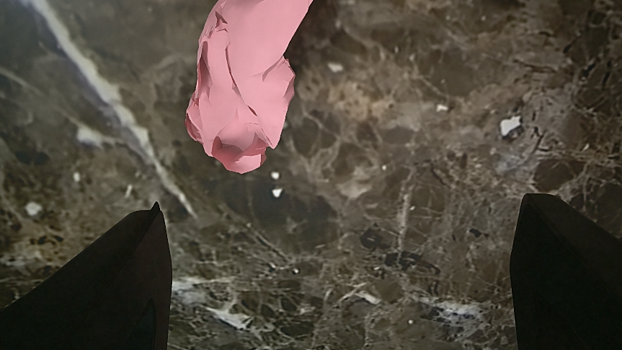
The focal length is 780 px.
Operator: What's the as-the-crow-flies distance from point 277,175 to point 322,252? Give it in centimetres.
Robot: 4.3 centimeters.
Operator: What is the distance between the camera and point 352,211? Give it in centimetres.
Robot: 27.3 centimeters.
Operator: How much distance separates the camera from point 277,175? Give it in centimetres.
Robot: 25.9 centimeters.
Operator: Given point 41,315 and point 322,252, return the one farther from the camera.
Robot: Point 322,252.
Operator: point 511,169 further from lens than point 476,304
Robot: No.
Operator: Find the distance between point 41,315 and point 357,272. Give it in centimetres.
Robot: 22.2 centimeters.
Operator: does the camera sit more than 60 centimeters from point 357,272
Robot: No.
